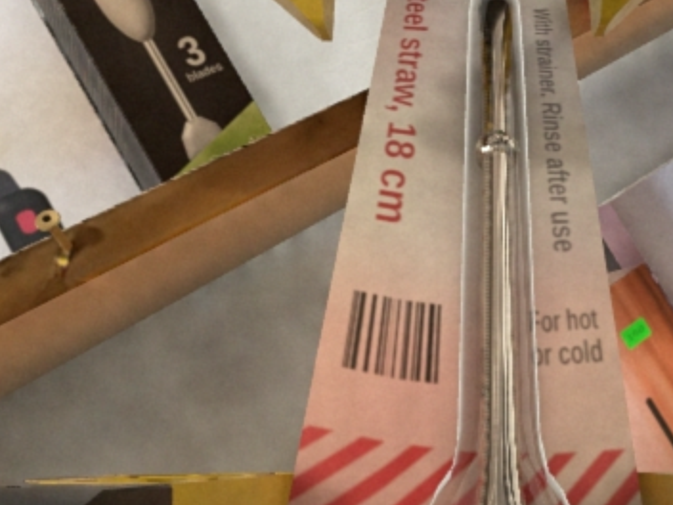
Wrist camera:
Find the depth of the metal straw at pixel 455,175.
The metal straw at pixel 455,175 sits about 17.2 cm away.
How far away does the spot at pixel 383,454 sit from the point where this was shot?
It's about 13.1 cm away.
Quick one: depth of the spot at pixel 631,228?
The spot at pixel 631,228 sits about 51.5 cm away.
In three-dimensional space, how far apart are the spot at pixel 389,481 and the metal straw at pixel 455,175?
Just about 7.1 cm.
Is distance camera to the spot at pixel 44,165 smaller than 61 cm?
yes
The spot at pixel 20,220 vs the spot at pixel 389,481: is the first one nearer the camera?
no
